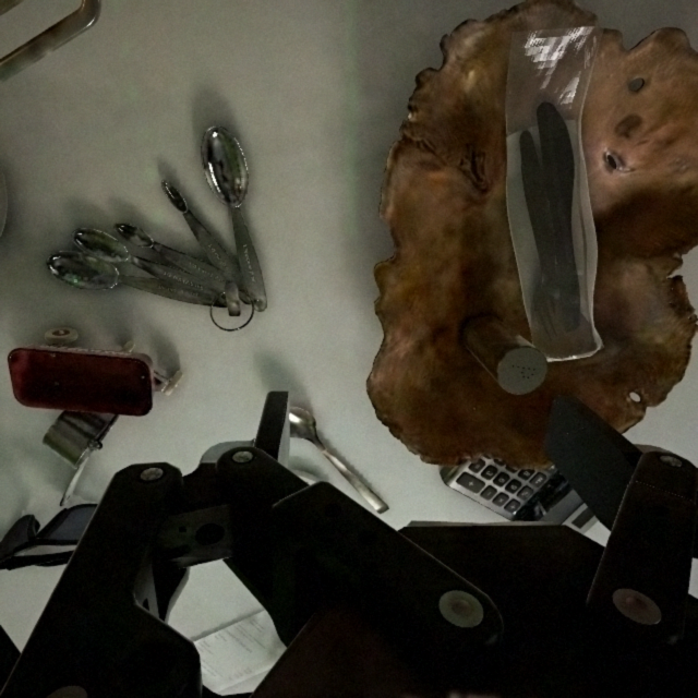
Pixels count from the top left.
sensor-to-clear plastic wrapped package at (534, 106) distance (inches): 11
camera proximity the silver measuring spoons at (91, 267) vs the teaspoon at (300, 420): silver measuring spoons
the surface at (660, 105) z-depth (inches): 11
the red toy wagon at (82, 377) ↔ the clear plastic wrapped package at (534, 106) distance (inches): 14
